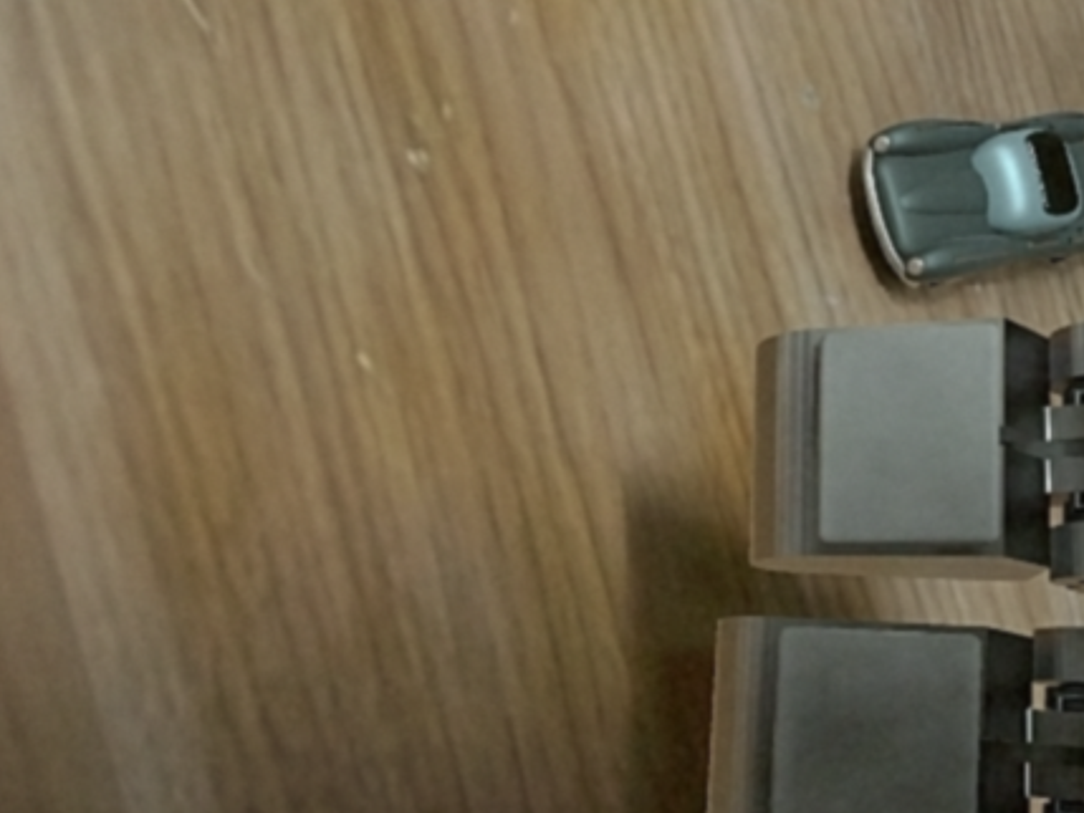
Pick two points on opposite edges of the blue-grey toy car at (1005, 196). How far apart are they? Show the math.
Real span ≈ 2.9 cm
Opposite edges: (991, 121), (1019, 262)
Apparent span = sqrt((1019 - 991)^2 + (262 - 121)^2) = 144 px
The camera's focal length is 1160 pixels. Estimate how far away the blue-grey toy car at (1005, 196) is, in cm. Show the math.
Distance = focal length * real span / apparent span = 1160 * 2.9 / 144 = 23.4 cm
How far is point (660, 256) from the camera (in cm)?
19.5
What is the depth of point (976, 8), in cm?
25.8
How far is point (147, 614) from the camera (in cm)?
14.1
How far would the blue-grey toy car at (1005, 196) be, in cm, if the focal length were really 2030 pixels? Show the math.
Distance = focal length * real span / apparent span = 2030 * 2.9 / 144 = 40.9 cm
